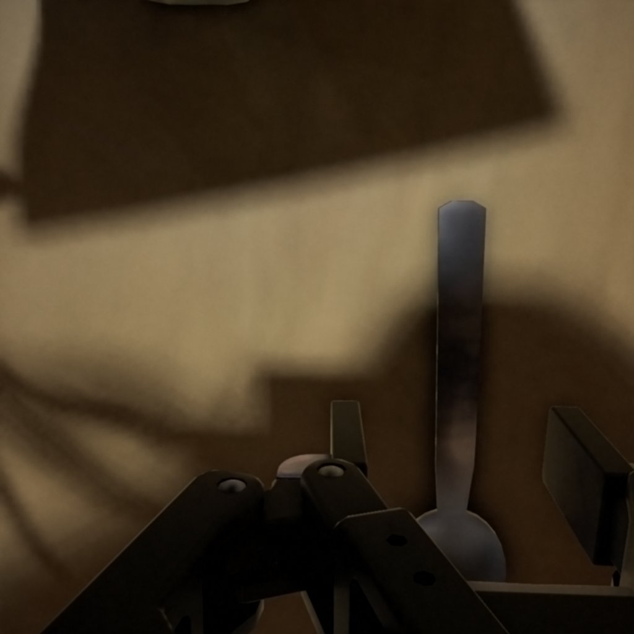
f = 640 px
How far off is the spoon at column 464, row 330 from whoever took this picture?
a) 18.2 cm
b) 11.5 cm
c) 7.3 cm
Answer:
a
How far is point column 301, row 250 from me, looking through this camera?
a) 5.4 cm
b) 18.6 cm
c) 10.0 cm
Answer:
b
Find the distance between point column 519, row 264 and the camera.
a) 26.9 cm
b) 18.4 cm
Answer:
b
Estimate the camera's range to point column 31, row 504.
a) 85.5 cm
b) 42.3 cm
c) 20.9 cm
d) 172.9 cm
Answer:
c
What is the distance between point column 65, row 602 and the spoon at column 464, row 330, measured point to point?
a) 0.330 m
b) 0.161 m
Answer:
b
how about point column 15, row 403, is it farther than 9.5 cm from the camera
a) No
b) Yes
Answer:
b
